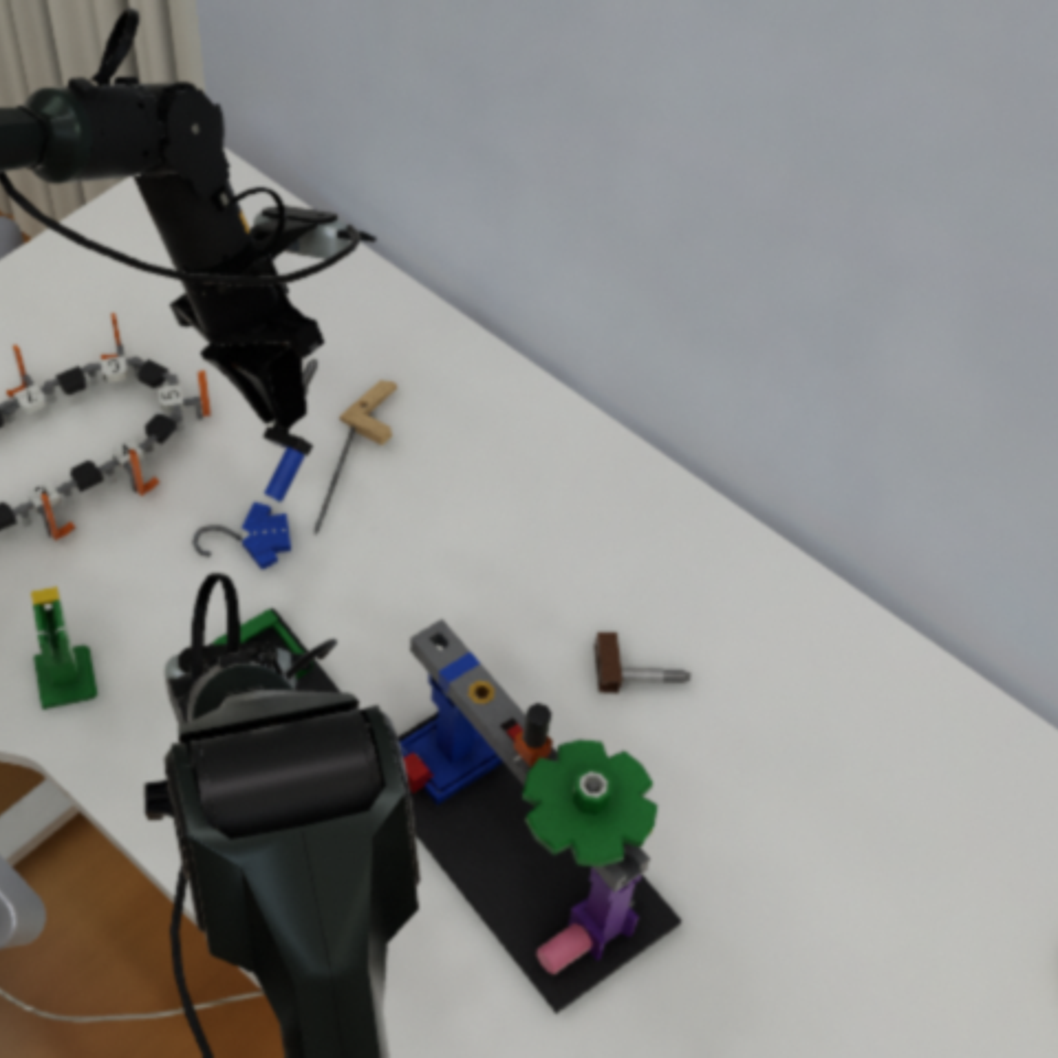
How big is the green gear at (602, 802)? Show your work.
Physical size ≈ 8.1 cm
Edge pixels: (529, 802), (654, 802)
Size in pixels = 654 - 529 = 125 px
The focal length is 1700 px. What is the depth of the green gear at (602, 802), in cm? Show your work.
Depth = focal length × physical size / size in pixels = 1700 × 8.1 / 125 = 110.2 cm
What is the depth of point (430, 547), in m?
1.412
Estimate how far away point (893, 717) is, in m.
1.319
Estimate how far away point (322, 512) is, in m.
1.426
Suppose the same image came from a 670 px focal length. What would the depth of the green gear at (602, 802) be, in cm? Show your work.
Depth = focal length × physical size / size in pixels = 670 × 8.1 / 125 = 43.4 cm
